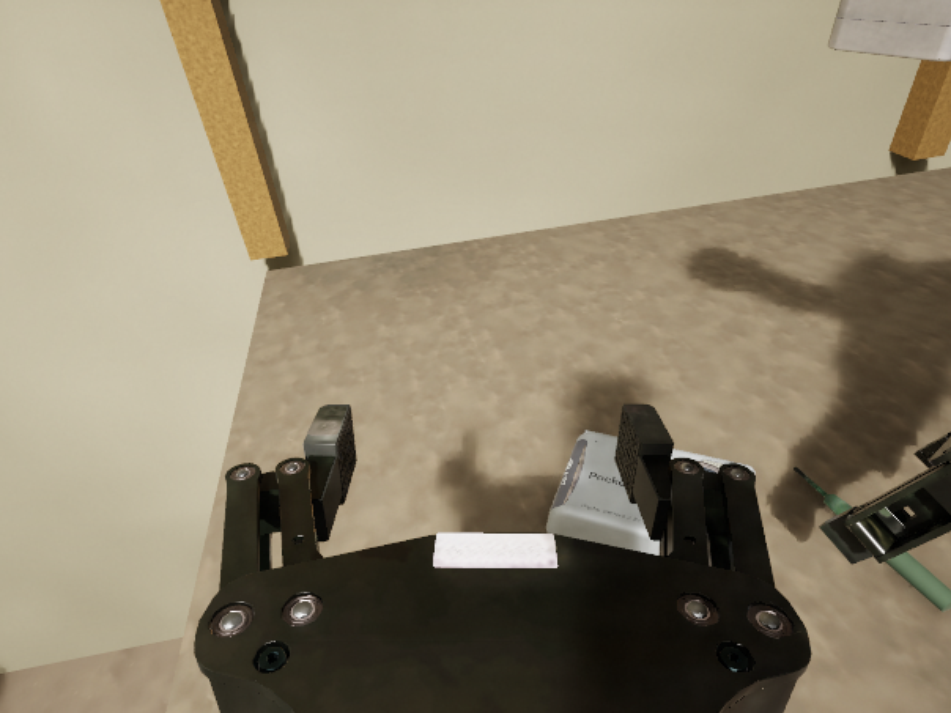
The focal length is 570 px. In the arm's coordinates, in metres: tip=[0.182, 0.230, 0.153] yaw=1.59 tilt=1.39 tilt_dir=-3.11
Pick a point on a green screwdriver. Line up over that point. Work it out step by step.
Green screwdriver: pixel (909, 565)
Going straight down, the gripper lands at: (509, 700)
Offset right in the picture ≈ 0.193 m
Offset up in the picture ≈ 0.050 m
Picture right, in the arm's axes = (cos(yaw), sin(yaw)) = (cos(1.59), sin(1.59)) = (-0.019, 1.000)
Picture up, in the arm's axes = (-sin(yaw), cos(yaw)) = (-1.000, -0.019)
Move = offset right · picture right + offset up · picture up = 0.193 · (-0.019, 1.000) + 0.050 · (-1.000, -0.019) = (-0.054, 0.192) m
Goal = tip + move = (0.182, 0.230) + (-0.054, 0.192) = (0.128, 0.422) m
Distance to move = √((-0.054)² + 0.192²) = 0.199 m
Lined up before the move (within 0.02 m)? 0.199 ≥ 0.02, so no
